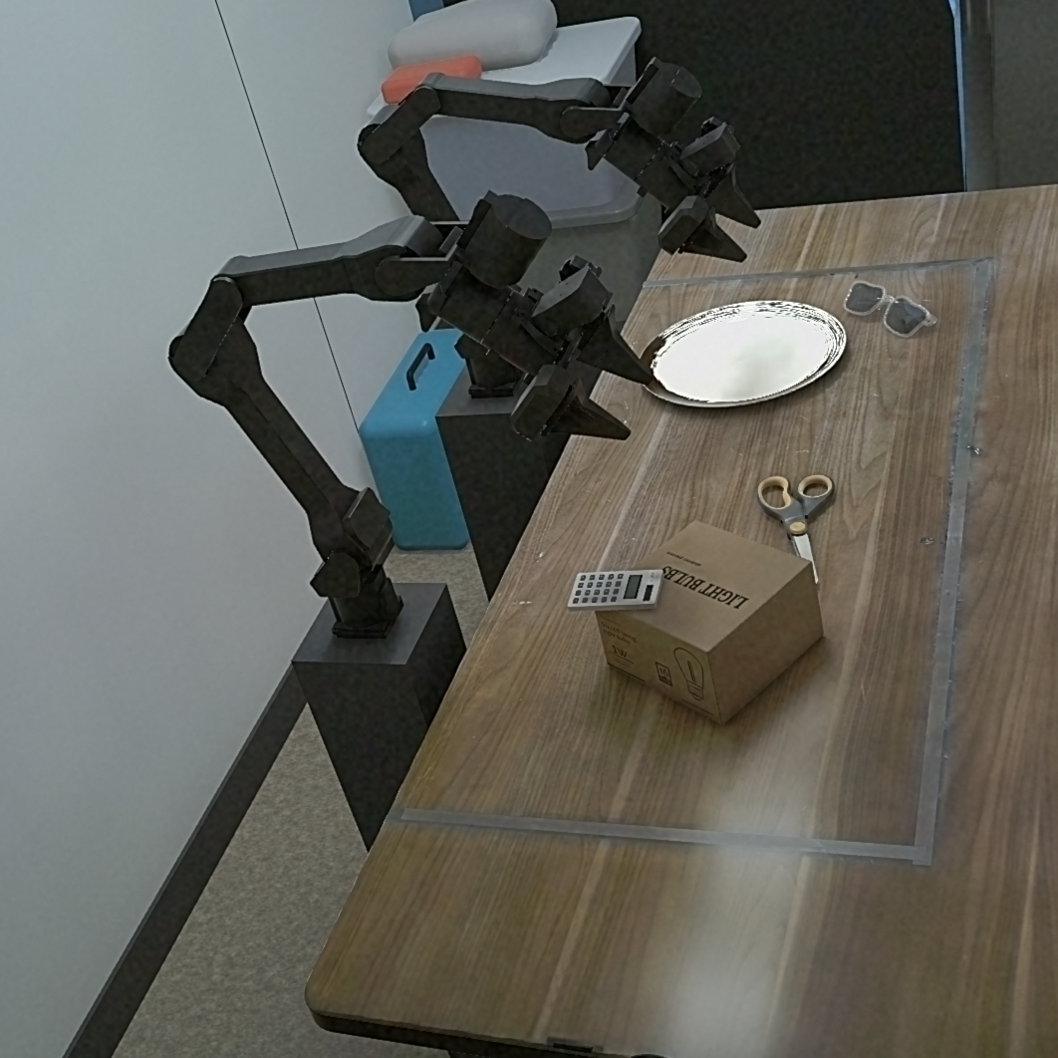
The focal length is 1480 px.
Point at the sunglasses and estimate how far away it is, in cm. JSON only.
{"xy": [862, 299], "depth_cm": 190.2}
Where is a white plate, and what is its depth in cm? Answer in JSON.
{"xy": [714, 358], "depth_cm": 191.2}
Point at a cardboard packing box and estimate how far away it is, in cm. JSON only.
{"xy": [713, 667], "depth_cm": 134.1}
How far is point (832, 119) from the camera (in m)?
3.262
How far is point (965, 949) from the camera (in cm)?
112.1
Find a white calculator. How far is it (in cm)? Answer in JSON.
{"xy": [639, 588], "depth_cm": 142.1}
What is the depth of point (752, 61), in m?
3.240
